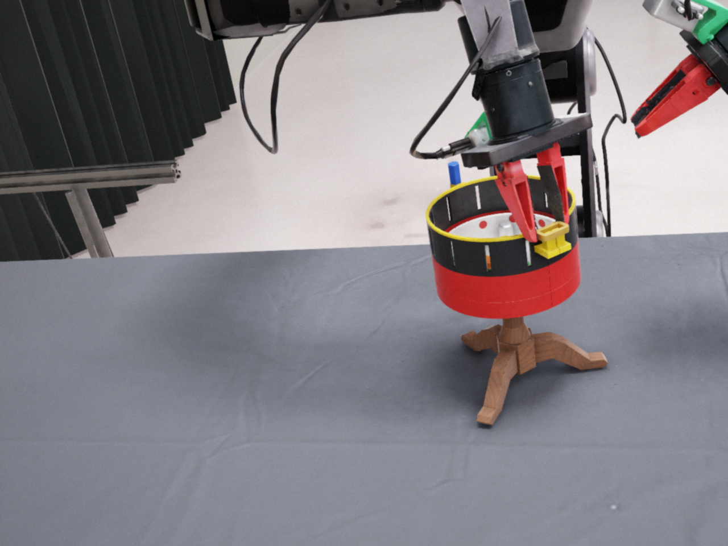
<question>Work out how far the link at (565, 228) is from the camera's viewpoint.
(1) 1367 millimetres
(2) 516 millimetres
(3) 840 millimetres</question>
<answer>(3)</answer>
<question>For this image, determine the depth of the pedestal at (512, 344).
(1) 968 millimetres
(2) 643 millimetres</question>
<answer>(1)</answer>
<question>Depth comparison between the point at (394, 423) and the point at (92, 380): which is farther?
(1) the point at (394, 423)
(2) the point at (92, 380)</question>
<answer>(2)</answer>
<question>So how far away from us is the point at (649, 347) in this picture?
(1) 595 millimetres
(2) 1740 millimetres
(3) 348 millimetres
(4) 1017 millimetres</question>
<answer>(4)</answer>
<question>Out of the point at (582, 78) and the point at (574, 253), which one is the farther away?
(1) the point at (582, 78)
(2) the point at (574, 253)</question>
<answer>(1)</answer>
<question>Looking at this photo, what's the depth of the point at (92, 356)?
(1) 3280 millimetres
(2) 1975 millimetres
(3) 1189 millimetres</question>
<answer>(3)</answer>
